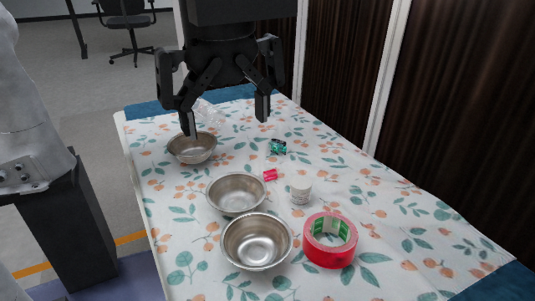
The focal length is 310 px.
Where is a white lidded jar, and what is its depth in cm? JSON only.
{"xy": [298, 196], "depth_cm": 69.3}
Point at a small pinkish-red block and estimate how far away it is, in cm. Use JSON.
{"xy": [269, 176], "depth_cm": 78.2}
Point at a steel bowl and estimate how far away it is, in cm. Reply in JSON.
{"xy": [248, 192], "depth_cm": 73.4}
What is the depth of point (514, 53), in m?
0.65
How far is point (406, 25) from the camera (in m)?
0.76
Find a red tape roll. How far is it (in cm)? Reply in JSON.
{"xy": [332, 223], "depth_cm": 62.6}
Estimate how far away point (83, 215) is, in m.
0.83
